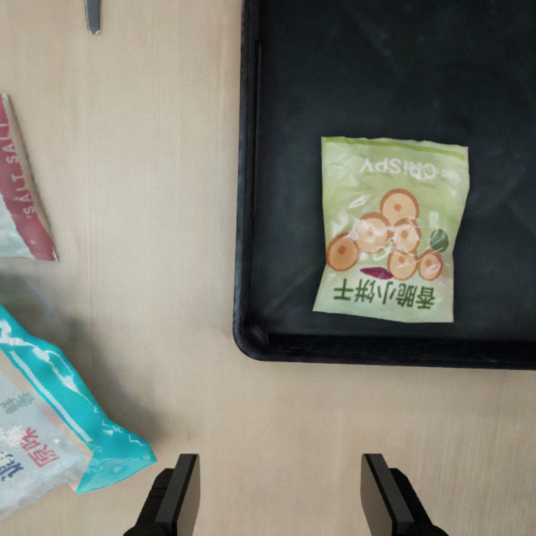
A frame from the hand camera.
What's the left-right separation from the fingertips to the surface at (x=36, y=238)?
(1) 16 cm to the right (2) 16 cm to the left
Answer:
(2) 16 cm to the left
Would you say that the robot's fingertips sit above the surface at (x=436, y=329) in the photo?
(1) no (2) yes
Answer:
(1) no
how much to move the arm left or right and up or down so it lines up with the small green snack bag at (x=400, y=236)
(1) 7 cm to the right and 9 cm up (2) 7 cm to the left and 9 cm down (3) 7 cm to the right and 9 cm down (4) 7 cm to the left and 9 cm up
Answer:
(1) 7 cm to the right and 9 cm up
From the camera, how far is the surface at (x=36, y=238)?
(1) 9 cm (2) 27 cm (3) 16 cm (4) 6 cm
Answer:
(2) 27 cm
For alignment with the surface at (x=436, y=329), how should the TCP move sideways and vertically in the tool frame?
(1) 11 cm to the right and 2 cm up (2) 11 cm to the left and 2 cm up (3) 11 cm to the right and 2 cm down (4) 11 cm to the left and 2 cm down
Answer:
(1) 11 cm to the right and 2 cm up
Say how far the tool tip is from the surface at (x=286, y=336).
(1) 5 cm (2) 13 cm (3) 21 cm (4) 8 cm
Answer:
(2) 13 cm
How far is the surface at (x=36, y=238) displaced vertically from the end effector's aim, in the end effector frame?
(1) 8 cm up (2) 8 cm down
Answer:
(1) 8 cm up
